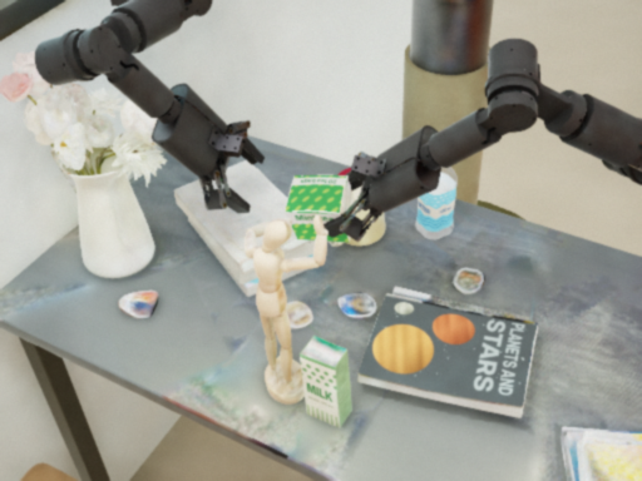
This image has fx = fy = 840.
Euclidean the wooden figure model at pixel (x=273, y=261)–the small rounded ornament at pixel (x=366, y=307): 1.1 feet.
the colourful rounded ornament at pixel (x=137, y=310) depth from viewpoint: 4.4 feet.
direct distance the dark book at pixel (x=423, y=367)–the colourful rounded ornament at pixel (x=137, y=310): 1.5 feet.
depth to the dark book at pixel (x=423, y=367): 3.9 feet.
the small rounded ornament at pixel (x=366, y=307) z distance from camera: 4.4 feet.
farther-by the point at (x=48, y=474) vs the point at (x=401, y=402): 0.9 feet.
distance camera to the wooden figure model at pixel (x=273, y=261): 3.4 feet.
